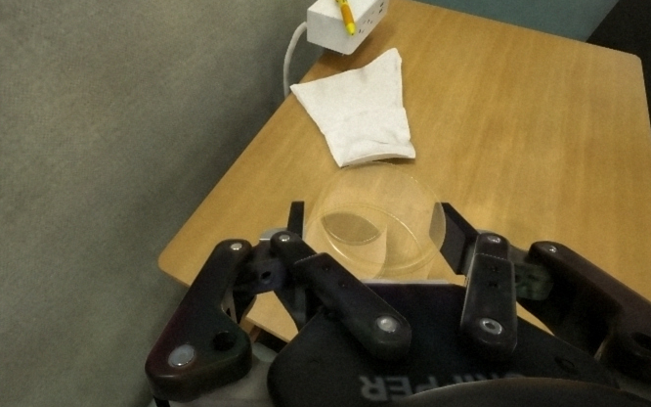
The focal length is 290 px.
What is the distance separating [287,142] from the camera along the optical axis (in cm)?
38.2

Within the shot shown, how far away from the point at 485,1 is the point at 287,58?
0.78 meters

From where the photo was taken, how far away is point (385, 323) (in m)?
0.07

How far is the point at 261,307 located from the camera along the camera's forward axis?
272 mm

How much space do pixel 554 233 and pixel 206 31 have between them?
0.47 m

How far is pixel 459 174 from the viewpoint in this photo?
0.37 meters

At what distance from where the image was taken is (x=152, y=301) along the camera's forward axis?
447mm

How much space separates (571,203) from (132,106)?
0.50m

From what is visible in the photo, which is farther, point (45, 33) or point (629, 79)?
point (629, 79)

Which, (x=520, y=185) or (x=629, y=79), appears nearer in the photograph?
(x=520, y=185)

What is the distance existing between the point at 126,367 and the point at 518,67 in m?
0.79

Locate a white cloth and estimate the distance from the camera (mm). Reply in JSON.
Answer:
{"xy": [339, 111], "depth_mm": 398}

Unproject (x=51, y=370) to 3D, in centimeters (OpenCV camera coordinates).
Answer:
(-32.2, 19.5, 32.2)

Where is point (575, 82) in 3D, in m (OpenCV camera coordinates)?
(0.383, -0.186, 0.477)

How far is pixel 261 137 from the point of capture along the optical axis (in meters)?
0.38

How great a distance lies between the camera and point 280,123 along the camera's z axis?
39.9 centimetres

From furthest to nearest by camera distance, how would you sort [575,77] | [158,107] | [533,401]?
[575,77] > [158,107] > [533,401]

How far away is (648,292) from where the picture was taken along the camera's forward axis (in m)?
0.30
